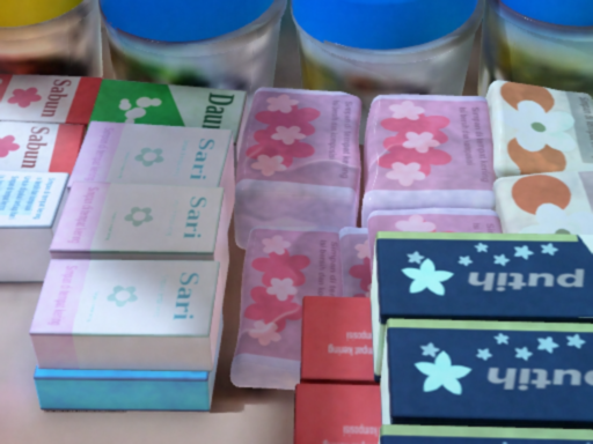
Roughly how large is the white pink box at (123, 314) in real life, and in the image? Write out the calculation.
Physical size ≈ 8.6 cm
Opposite edges: (35, 313), (220, 316)
Size in pixels = √((220 − 35)² + (316 − 313)²) = 185 px
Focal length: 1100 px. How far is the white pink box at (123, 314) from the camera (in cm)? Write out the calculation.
Distance from the camera = focal length × physical size / size in pixels = 1100 × 8.6 / 185 = 51.1 cm
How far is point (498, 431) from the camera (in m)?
0.352
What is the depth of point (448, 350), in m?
0.378
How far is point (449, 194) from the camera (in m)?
0.593
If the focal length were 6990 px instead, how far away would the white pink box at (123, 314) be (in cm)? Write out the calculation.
Distance from the camera = focal length × physical size / size in pixels = 6990 × 8.6 / 185 = 324.9 cm
